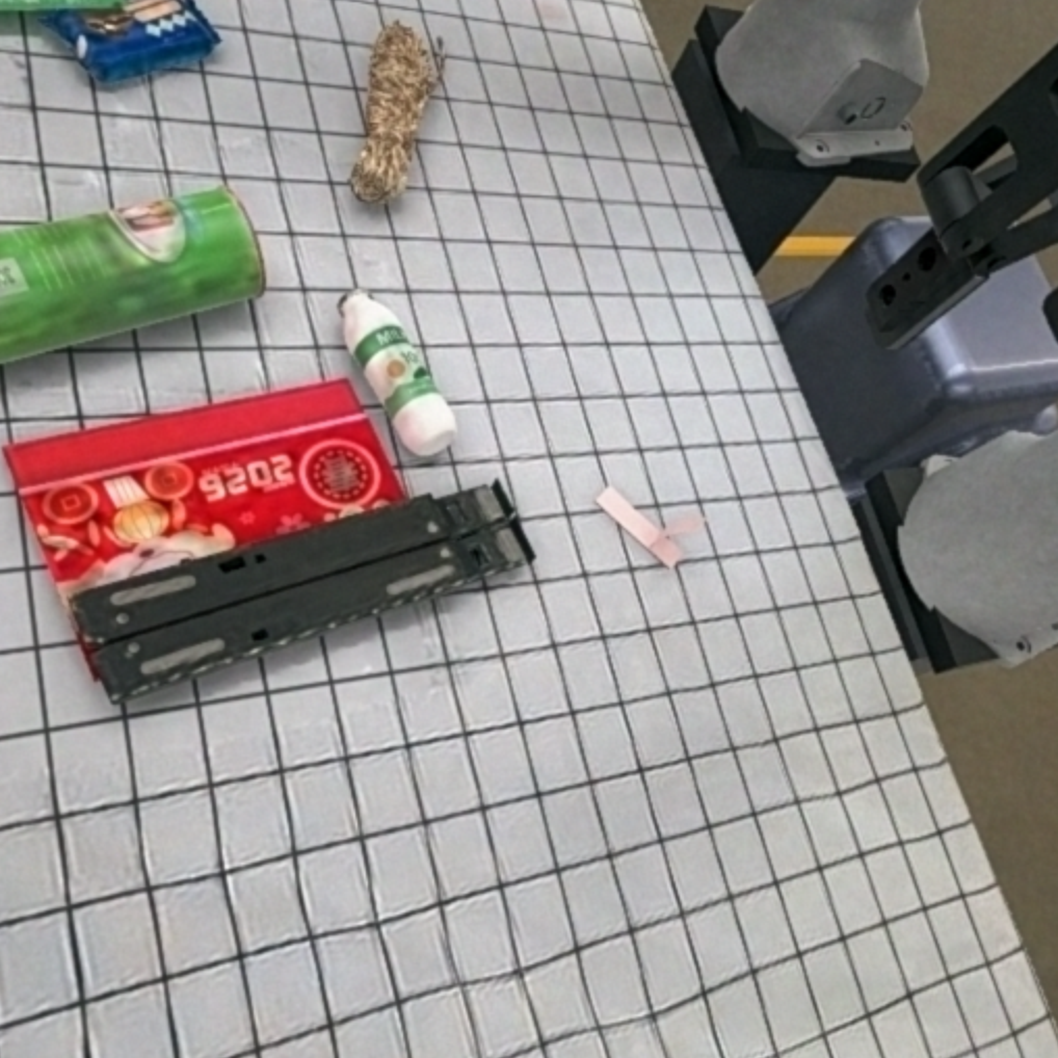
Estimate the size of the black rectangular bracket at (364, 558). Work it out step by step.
Physical size ≈ 26.3 cm
Endpoints: (97, 648), (514, 509)
Size in the image = sqrt((514 - 97)^2 + (648 - 509)^2) = 440 px
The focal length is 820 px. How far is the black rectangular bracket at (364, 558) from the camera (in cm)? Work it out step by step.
Distance = focal length * physical size / size in the image = 820 * 26.3 / 440 = 49.0 cm
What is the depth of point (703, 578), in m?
0.608
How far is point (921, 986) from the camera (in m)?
0.564
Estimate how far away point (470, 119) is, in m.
0.671
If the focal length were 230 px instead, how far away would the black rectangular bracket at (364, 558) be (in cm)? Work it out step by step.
Distance = focal length * physical size / size in the image = 230 * 26.3 / 440 = 13.7 cm
